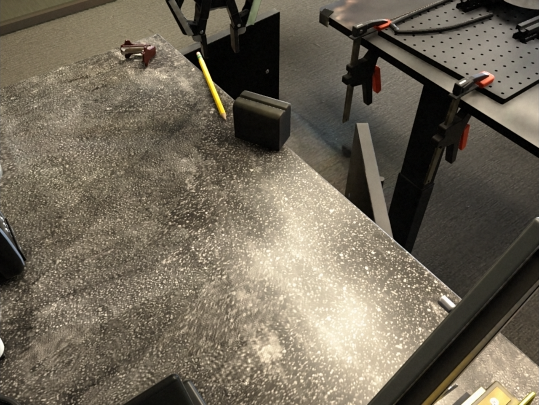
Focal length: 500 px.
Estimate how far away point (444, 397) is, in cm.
46.1
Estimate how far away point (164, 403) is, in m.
0.335
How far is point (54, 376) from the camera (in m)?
0.476
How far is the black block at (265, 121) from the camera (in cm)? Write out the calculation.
True size: about 8.3 cm
Edge pixels: (232, 112), (290, 129)
Size in pixels = sqrt((290 - 232)^2 + (129 - 112)^2) = 60 px
Depth = focal length * true size / size in pixels = 500 * 8.3 / 60 = 69.2 cm
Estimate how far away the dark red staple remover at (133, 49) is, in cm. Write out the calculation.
True size: about 5.1 cm
Edge pixels: (122, 44), (151, 57)
Size in pixels = sqrt((151 - 122)^2 + (57 - 44)^2) = 32 px
Depth = focal length * true size / size in pixels = 500 * 5.1 / 32 = 79.7 cm
